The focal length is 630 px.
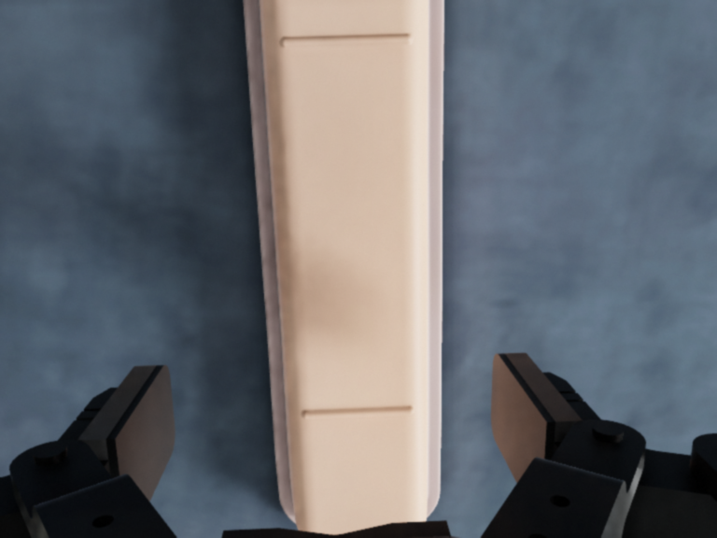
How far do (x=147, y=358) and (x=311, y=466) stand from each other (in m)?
0.061

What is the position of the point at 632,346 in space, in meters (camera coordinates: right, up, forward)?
(0.087, -0.025, 0.201)

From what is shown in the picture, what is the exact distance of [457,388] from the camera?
203mm

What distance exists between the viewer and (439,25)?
168mm

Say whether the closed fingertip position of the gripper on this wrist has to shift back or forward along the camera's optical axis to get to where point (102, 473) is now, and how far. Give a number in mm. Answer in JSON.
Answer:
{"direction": "back", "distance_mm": 55}

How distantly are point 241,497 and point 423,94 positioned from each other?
0.142m

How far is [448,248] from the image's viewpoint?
19.1 cm

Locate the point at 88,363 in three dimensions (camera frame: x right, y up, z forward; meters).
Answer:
(-0.084, -0.029, 0.197)

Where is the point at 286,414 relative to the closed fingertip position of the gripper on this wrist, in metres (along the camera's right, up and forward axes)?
(-0.016, -0.015, 0.041)

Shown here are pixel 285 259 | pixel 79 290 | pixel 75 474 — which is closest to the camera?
pixel 75 474

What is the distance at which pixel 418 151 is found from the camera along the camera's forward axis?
0.528 feet

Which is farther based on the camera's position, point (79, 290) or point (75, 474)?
point (79, 290)

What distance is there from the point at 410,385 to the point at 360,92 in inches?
3.14

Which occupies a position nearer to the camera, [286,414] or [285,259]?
[285,259]

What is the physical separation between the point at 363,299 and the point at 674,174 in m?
0.100

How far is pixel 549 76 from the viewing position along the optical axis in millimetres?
179

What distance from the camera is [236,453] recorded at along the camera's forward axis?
0.677 ft

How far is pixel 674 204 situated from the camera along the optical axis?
0.621 ft

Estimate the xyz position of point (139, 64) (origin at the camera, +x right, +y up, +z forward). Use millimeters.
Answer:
(-60, 56, 175)

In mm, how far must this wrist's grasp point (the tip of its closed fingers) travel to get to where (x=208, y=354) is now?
60

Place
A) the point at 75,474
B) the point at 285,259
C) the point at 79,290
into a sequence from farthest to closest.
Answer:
the point at 79,290 → the point at 285,259 → the point at 75,474

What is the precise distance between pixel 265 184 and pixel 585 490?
12.2cm

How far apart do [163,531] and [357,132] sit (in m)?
0.108

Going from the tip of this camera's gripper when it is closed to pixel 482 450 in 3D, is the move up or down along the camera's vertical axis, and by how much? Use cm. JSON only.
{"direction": "down", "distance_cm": 3.0}

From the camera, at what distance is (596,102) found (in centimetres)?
18.1

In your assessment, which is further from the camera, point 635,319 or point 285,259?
point 635,319

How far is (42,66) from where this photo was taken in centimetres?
17.4
